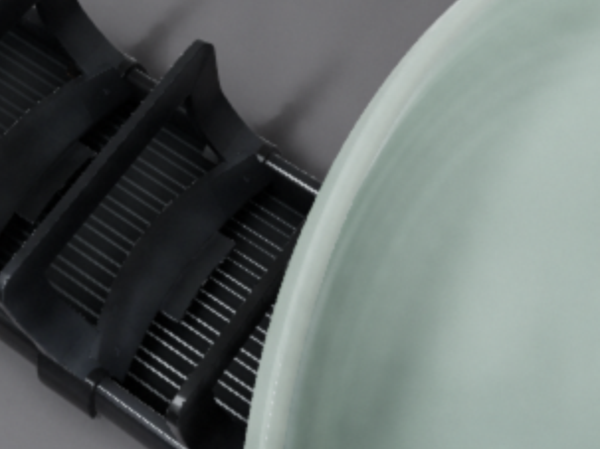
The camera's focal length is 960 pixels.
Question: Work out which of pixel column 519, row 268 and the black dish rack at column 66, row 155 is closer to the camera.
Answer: Pixel column 519, row 268, I think.

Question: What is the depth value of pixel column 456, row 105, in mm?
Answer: About 157mm.

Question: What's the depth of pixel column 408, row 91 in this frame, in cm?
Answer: Somewhere near 12cm.

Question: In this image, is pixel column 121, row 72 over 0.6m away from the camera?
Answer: No.

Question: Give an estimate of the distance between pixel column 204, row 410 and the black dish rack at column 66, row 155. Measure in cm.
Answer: Around 13cm, point to point.

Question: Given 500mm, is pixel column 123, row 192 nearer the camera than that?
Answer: Yes.

